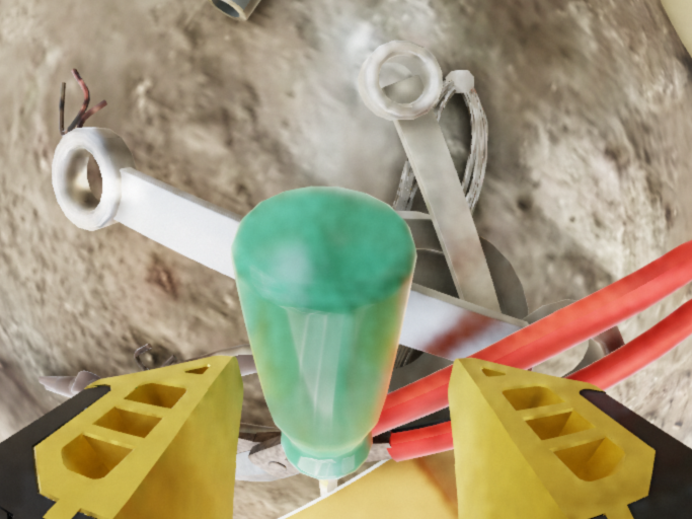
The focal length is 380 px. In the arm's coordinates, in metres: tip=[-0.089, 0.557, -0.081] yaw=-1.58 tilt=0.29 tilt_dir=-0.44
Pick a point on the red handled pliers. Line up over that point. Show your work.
Red handled pliers: pixel (571, 332)
Where the gripper would land: (339, 346)
Offset right in the picture ≈ 0.066 m
Offset up in the picture ≈ 0.006 m
Picture right, in the arm's axes = (cos(yaw), sin(yaw)) = (cos(-1.58), sin(-1.58)) = (-0.009, -1.000)
Picture up, in the arm's axes = (-sin(yaw), cos(yaw)) = (1.000, -0.009)
Move = offset right * picture right + offset up * picture up = 0.066 * (-0.009, -1.000) + 0.006 * (1.000, -0.009) = (0.005, -0.066) m
New position = tip + move = (-0.089, 0.557) + (0.005, -0.066) = (-0.084, 0.491) m
Length of the move = sqrt(0.005^2 + (-0.066)^2) = 0.066 m
Lined up before moving (within 0.02 m)? 0.066 >= 0.02, so no
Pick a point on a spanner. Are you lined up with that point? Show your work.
Spanner: pixel (408, 108)
Where the gripper would land: (339, 346)
Offset right in the picture ≈ 0.024 m
Offset up in the picture ≈ 0.070 m
Picture right, in the arm's axes = (cos(yaw), sin(yaw)) = (cos(-1.58), sin(-1.58)) = (-0.009, -1.000)
Picture up, in the arm's axes = (-sin(yaw), cos(yaw)) = (1.000, -0.009)
Move = offset right * picture right + offset up * picture up = 0.024 * (-0.009, -1.000) + 0.070 * (1.000, -0.009) = (0.070, -0.025) m
New position = tip + move = (-0.089, 0.557) + (0.070, -0.025) = (-0.019, 0.532) m
Length of the move = sqrt(0.070^2 + (-0.025)^2) = 0.074 m
Lined up (within 0.02 m)? 0.074 >= 0.02, so no
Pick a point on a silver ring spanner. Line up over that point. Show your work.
Silver ring spanner: pixel (152, 199)
Where the gripper would land: (339, 346)
Offset right in the picture ≈ -0.067 m
Offset up in the picture ≈ 0.039 m
Picture right, in the arm's axes = (cos(yaw), sin(yaw)) = (cos(-1.58), sin(-1.58)) = (-0.009, -1.000)
Picture up, in the arm's axes = (-sin(yaw), cos(yaw)) = (1.000, -0.009)
Move = offset right * picture right + offset up * picture up = -0.067 * (-0.009, -1.000) + 0.039 * (1.000, -0.009) = (0.040, 0.067) m
New position = tip + move = (-0.089, 0.557) + (0.040, 0.067) = (-0.049, 0.624) m
Length of the move = sqrt(0.040^2 + 0.067^2) = 0.078 m
Lined up before moving (within 0.02 m)? 0.078 >= 0.02, so no
